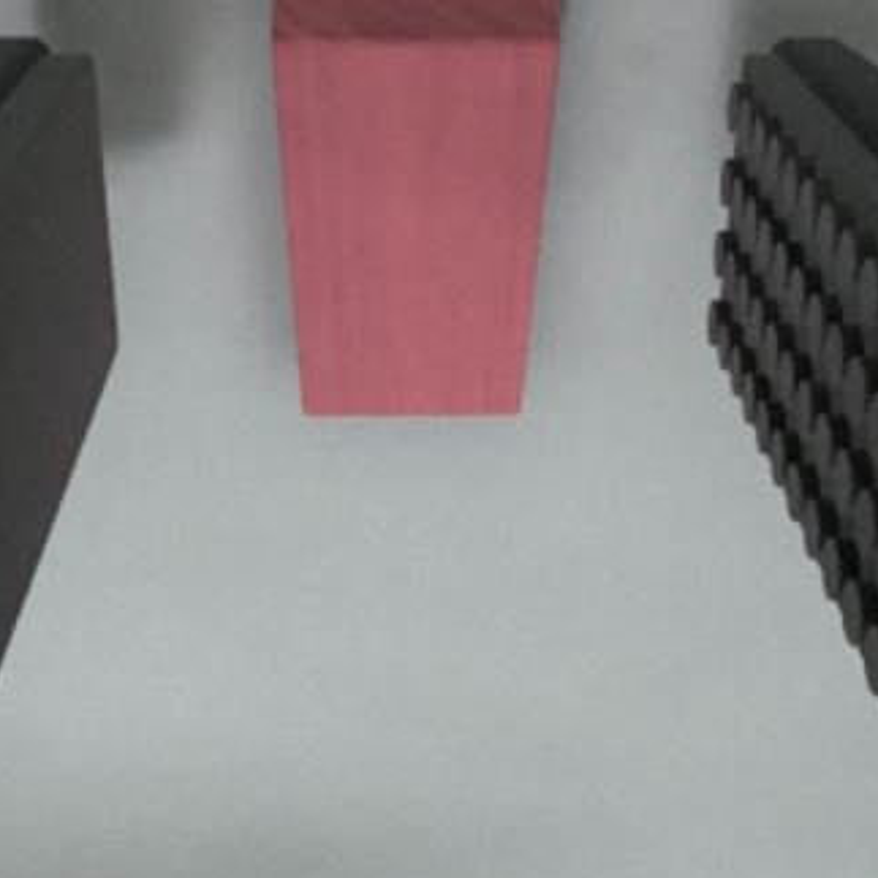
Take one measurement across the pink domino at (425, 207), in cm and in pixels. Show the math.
Real size ≈ 1.9 cm
Opposite edges: (286, 207), (542, 207)
Apparent size = 542 - 286 = 256 px
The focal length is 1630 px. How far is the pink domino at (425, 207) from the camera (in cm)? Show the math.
Distance from the camera = focal length · real size / apparent size = 1630 · 1.9 / 256 = 12.1 cm
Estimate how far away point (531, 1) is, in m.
0.11
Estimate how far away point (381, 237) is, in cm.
12.1
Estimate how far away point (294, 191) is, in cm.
11.7
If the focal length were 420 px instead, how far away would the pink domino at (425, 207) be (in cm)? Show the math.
Distance from the camera = focal length · real size / apparent size = 420 · 1.9 / 256 = 3.1 cm
